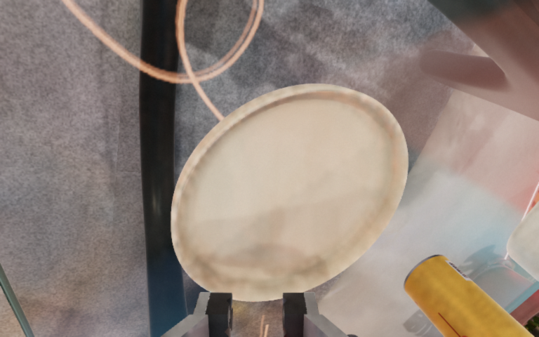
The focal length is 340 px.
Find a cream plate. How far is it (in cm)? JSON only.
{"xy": [283, 225], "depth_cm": 29.2}
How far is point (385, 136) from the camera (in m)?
0.280
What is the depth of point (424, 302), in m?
0.385
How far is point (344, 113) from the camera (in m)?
0.259
